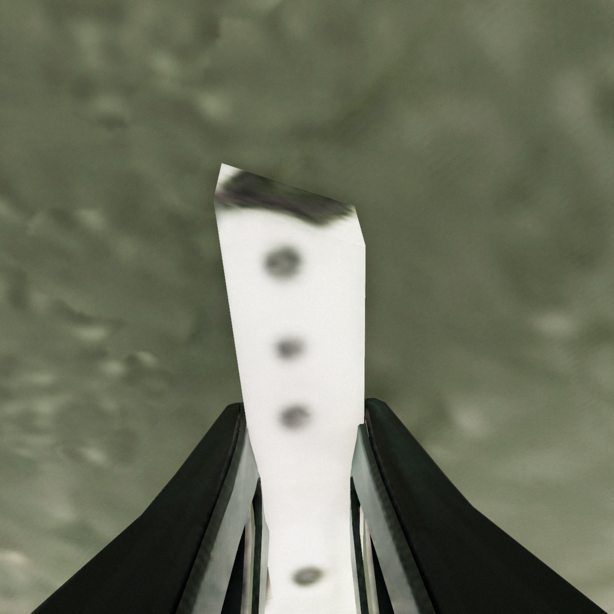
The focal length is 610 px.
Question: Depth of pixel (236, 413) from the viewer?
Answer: 3.7 inches

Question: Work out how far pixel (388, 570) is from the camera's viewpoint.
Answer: 2.5 inches

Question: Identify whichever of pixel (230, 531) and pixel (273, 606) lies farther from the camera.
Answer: pixel (273, 606)

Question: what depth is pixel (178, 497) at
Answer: 2.7 inches

